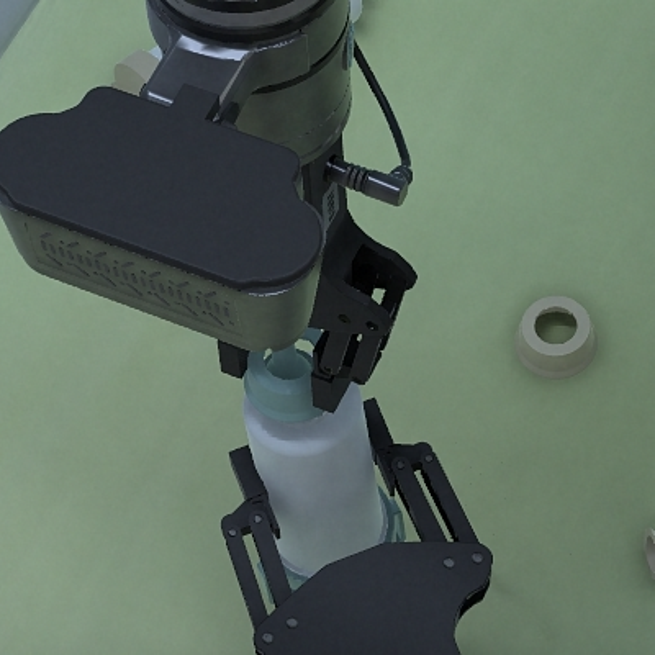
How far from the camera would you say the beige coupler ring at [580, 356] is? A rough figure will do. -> Estimated at 1.3 metres.
